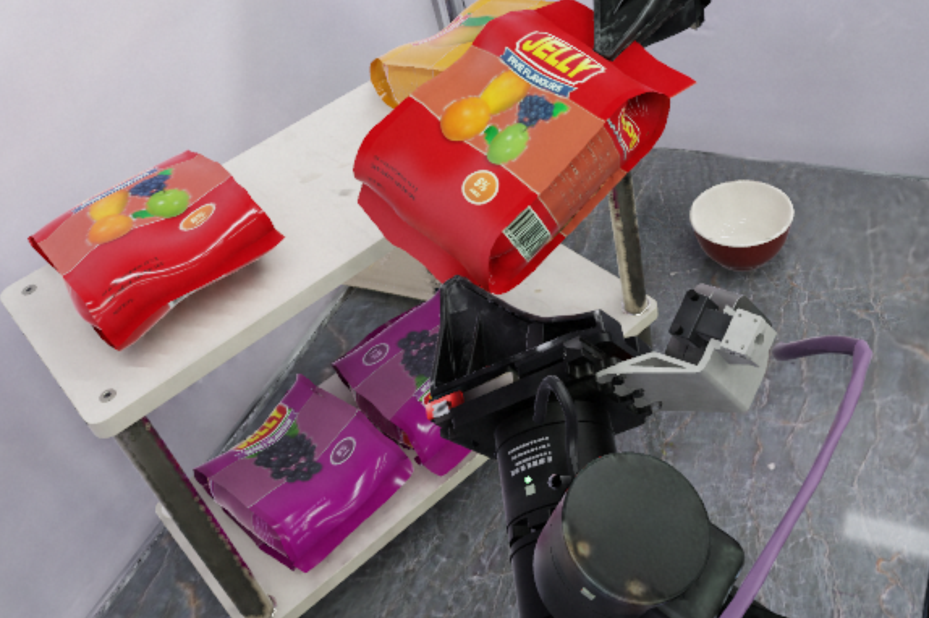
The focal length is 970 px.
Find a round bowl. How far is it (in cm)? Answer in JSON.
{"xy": [733, 222], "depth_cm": 116.8}
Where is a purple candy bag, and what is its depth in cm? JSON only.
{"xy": [277, 499], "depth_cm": 85.1}
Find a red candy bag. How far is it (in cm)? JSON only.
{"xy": [515, 188], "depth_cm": 52.5}
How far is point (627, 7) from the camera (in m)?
0.605
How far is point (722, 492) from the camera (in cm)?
91.2
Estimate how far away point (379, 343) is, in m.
0.961
